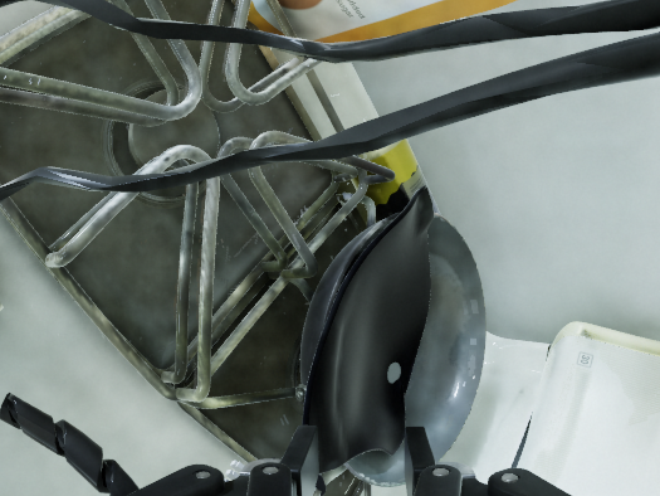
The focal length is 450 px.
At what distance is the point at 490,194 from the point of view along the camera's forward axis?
43.0 cm

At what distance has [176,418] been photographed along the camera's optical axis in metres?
0.269

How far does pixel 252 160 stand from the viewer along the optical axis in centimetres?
9.4

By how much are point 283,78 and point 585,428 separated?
38.1 centimetres

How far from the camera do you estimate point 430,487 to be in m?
0.102

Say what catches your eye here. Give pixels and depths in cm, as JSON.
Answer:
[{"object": "black curved sheet", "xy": [390, 288], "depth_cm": 31.0}, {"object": "stove grate", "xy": [182, 281], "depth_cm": 23.8}]

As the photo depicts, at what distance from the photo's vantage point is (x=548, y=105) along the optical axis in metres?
0.330

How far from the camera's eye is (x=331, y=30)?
0.300 m

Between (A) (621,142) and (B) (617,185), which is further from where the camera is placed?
(B) (617,185)

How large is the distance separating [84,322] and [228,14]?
0.235 meters

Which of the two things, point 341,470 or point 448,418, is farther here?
point 448,418

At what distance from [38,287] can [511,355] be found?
478 mm

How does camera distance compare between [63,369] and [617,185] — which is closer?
[63,369]

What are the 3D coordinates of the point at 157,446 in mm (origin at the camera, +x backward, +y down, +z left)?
(-257, 125, 114)

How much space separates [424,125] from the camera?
0.236 feet

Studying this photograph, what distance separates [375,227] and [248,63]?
16.2 centimetres

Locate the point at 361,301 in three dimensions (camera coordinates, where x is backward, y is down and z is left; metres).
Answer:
(-0.272, 0.033, -0.019)

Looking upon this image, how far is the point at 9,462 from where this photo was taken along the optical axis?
0.621ft
